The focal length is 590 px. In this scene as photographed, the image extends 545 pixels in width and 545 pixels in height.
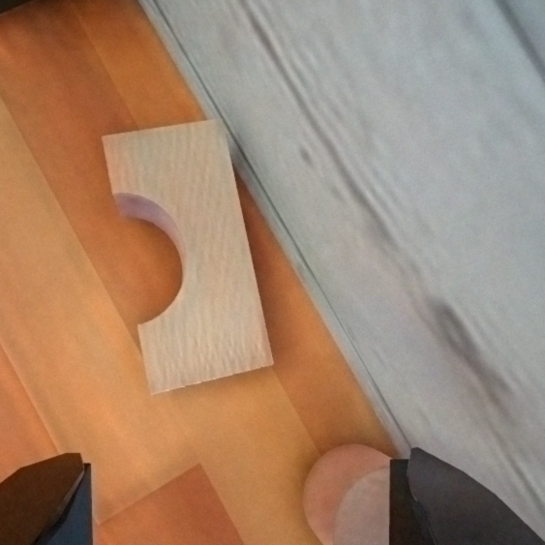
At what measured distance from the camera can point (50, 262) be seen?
15.9 cm

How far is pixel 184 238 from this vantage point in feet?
0.451

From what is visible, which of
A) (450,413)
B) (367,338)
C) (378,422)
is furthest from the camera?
(378,422)

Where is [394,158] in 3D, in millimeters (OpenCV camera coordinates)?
(18, -17, 86)

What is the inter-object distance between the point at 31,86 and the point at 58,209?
0.119 ft

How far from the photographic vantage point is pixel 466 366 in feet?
0.332

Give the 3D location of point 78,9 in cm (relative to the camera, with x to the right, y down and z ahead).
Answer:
(-5.6, -7.7, 16.9)

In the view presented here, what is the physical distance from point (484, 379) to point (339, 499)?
56 mm

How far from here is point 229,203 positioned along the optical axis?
14.0cm

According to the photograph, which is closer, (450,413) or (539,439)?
(539,439)

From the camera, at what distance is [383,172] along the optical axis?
0.301 feet

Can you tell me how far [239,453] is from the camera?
0.535 ft

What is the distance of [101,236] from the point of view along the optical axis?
16.3 cm

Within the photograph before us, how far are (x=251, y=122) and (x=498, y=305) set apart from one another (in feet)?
0.252

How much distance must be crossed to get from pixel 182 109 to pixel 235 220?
1.96 inches

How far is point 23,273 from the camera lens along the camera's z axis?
0.158 metres

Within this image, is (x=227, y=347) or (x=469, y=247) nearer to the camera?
(x=469, y=247)

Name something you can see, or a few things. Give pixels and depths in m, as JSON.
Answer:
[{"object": "wooden arch", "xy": [214, 340], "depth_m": 0.136}]
